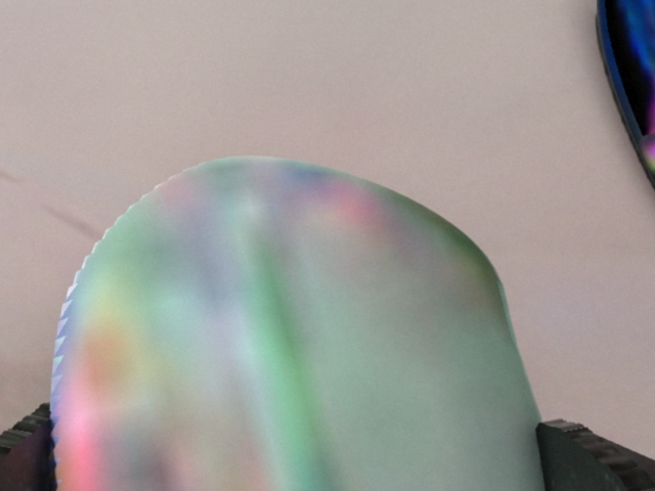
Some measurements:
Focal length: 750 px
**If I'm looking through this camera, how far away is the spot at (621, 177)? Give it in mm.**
242

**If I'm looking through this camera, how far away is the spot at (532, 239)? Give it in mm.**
224

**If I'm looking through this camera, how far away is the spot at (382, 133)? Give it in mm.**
241

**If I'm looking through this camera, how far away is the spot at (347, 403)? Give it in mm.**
96

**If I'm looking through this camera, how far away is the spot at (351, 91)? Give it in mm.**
251

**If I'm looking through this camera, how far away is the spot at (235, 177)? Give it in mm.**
107

